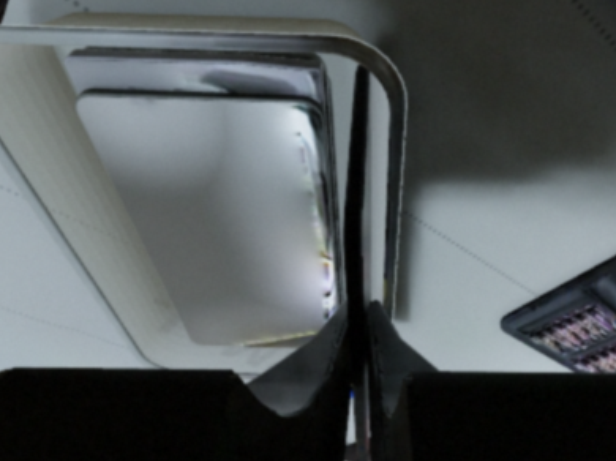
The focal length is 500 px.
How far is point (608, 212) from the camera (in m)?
0.207
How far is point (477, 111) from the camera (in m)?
0.172
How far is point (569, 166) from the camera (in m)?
0.190
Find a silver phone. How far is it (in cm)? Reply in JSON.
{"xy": [188, 78], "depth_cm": 14.1}
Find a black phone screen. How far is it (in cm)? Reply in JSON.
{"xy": [356, 248], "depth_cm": 10.1}
